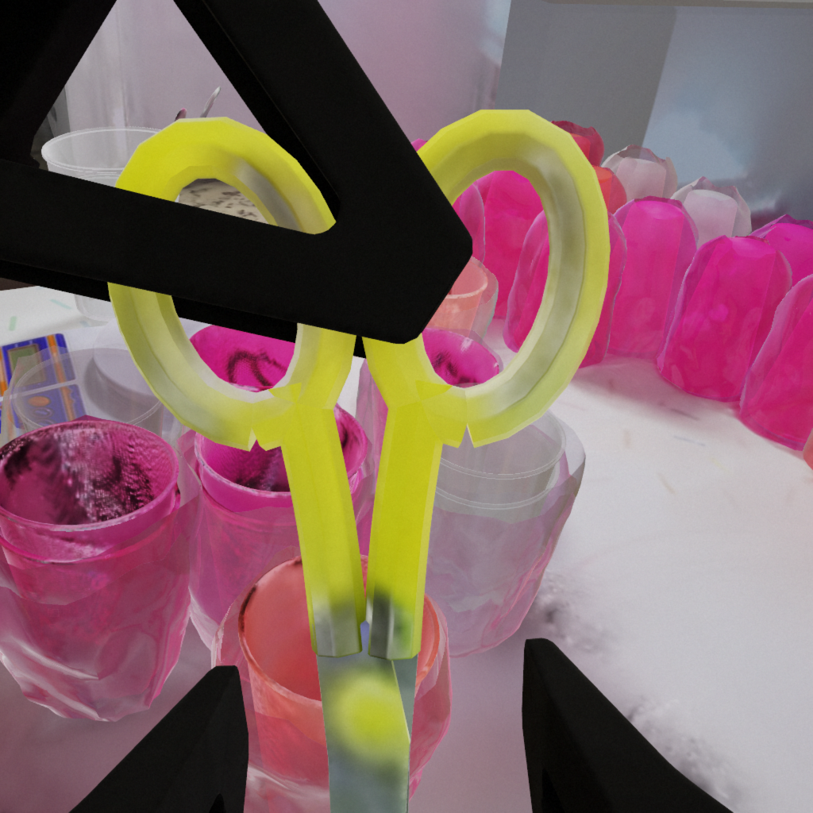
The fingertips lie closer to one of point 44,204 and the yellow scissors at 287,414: the yellow scissors at 287,414.
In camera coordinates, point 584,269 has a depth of 4.0 in.
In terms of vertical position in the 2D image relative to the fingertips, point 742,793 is further down.
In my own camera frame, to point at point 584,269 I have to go up.
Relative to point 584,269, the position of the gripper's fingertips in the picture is lower.
